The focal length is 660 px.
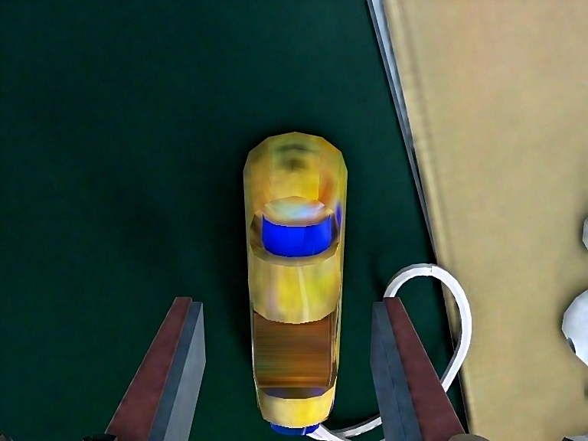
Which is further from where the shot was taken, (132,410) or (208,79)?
(208,79)

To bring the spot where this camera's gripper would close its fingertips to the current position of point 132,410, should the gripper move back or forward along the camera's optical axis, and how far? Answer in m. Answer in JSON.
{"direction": "back", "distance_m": 0.051}

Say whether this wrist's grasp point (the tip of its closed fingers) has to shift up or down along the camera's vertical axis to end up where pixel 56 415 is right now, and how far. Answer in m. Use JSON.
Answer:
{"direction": "down", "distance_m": 0.042}

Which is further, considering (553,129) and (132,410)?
(553,129)

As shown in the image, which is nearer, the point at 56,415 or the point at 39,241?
the point at 39,241

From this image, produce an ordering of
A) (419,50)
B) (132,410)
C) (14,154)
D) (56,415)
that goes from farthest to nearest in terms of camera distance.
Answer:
(56,415)
(14,154)
(419,50)
(132,410)

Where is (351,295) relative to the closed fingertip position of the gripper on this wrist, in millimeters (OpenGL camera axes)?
(20, 6, -30)

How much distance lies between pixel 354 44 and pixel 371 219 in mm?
53

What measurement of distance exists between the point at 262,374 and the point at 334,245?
41 mm

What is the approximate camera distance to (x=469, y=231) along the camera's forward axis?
0.187 meters

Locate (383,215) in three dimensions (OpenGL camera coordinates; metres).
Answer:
(0.027, 0.001, -0.196)

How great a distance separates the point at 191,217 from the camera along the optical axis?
197mm

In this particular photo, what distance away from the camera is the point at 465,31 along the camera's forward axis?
0.157 meters

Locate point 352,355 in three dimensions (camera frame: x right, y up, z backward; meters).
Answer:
(0.020, -0.046, -0.227)

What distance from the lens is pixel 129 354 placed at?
0.227 metres

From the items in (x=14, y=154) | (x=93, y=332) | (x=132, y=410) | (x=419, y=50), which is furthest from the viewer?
(x=93, y=332)

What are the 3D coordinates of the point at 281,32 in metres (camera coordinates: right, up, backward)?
(-0.003, 0.047, -0.167)

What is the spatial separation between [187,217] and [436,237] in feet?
0.239

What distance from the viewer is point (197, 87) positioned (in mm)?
175

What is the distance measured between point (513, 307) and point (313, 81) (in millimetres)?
93

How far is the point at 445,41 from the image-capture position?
15.8 cm

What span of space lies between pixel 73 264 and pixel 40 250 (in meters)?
0.011

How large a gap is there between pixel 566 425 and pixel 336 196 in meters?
0.131

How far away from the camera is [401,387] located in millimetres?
140

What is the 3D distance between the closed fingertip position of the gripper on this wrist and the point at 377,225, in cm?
4.2

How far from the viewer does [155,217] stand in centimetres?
19.7

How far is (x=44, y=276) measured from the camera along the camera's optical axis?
0.686 feet
